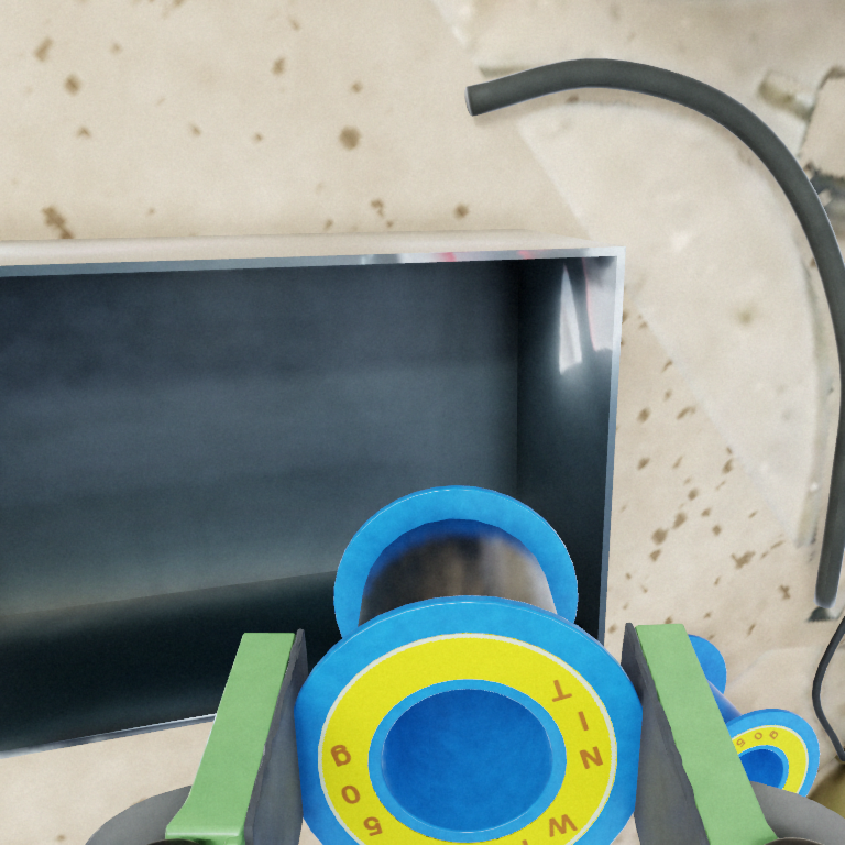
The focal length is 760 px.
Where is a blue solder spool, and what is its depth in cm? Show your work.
Location: (451, 624)
Endpoints: (316, 665), (620, 665)
Size in pixels = 620 − 316 = 304 px
Actual size ≈ 4.0 cm
Distance = focal length × actual size / size in pixels = 760 × 4.0 / 304 = 10.0 cm
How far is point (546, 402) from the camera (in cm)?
20.1
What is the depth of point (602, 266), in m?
0.164
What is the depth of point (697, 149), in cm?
21.6
